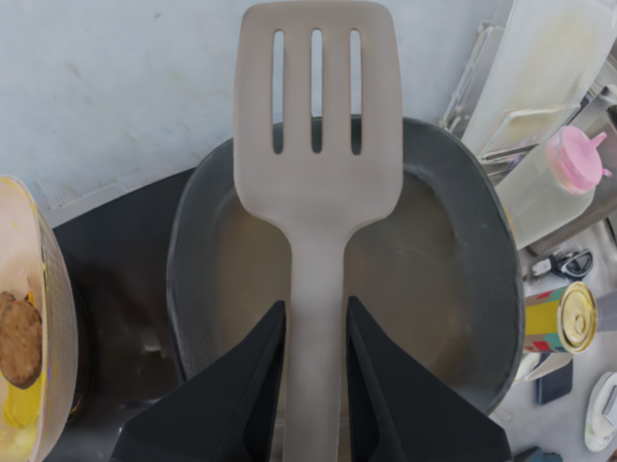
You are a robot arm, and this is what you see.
Determine the left-right offset of the black scissors from the fingertips. Answer in mm. Digits only. Use signs: + is right.
=> 371
does the container at 564,312 fall within 400 mm of gripper tips
Return a boolean.
=> True
Depth to the black scissors, please. Answer in mm. Digits only.
=> 307
